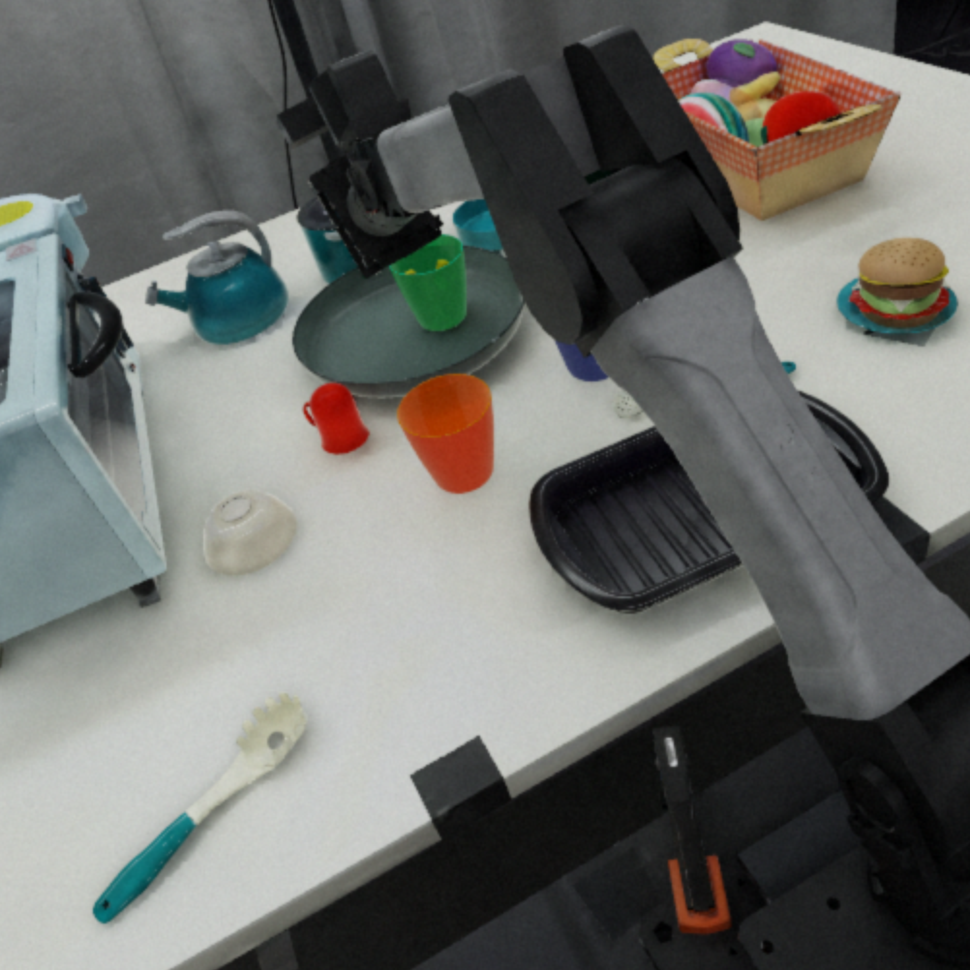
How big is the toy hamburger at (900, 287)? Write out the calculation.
True size ≈ 7.9 cm
Edge pixels: (900, 238), (900, 329)
Size in the image = 329 - 238 = 91 px
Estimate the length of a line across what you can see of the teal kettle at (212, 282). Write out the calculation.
True size ≈ 13.5 cm
Edge pixels: (164, 305), (270, 255)
Size in the image = √((270 - 164)² + (305 - 255)²) = 117 px
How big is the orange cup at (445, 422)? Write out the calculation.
True size ≈ 9.5 cm
Edge pixels: (445, 376), (445, 489)
Size in the image = 489 - 376 = 113 px
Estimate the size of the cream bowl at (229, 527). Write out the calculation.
True size ≈ 7.5 cm
Edge pixels: (203, 532), (295, 532)
Size in the image = 295 - 203 = 92 px
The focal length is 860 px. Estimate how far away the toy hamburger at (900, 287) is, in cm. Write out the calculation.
Depth = focal length · true size / size in the image = 860 · 7.9 / 91 = 74.7 cm
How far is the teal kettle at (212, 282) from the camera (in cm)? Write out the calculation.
Depth = focal length · true size / size in the image = 860 · 13.5 / 117 = 99.2 cm
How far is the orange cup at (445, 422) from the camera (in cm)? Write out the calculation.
Depth = focal length · true size / size in the image = 860 · 9.5 / 113 = 72.3 cm
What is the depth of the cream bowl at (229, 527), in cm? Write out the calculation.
Depth = focal length · true size / size in the image = 860 · 7.5 / 92 = 70.1 cm
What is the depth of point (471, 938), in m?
0.494
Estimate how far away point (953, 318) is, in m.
0.761
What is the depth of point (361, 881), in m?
0.525
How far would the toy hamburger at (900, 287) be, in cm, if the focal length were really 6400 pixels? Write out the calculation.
Depth = focal length · true size / size in the image = 6400 · 7.9 / 91 = 555.6 cm
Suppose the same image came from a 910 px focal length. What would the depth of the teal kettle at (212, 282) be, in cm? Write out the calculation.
Depth = focal length · true size / size in the image = 910 · 13.5 / 117 = 105.0 cm
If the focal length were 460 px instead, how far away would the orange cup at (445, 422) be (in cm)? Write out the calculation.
Depth = focal length · true size / size in the image = 460 · 9.5 / 113 = 38.7 cm
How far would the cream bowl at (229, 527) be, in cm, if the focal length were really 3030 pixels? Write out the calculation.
Depth = focal length · true size / size in the image = 3030 · 7.5 / 92 = 247.0 cm
